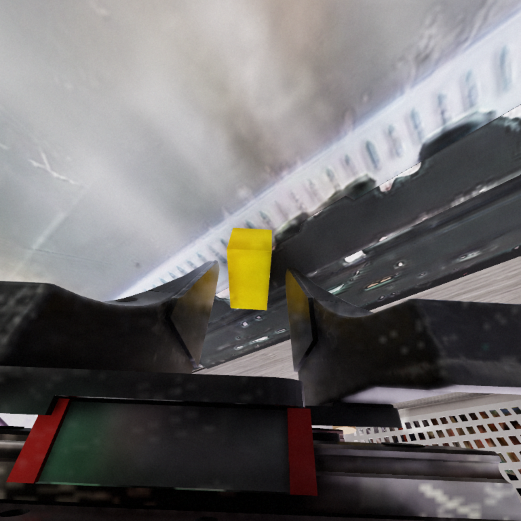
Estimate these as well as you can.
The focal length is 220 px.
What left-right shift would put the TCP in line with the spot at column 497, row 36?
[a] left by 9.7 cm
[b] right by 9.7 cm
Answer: [b]
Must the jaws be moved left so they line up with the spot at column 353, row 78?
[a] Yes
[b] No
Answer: [b]
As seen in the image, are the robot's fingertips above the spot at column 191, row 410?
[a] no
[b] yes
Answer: [b]
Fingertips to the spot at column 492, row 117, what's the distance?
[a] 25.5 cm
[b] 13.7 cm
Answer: [b]
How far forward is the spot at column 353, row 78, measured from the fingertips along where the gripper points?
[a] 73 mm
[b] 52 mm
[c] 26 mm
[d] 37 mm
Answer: [d]
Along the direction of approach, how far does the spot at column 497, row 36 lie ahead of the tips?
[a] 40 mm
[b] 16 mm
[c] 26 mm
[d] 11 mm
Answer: [a]
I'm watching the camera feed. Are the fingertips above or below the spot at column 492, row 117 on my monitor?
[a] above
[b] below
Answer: [b]
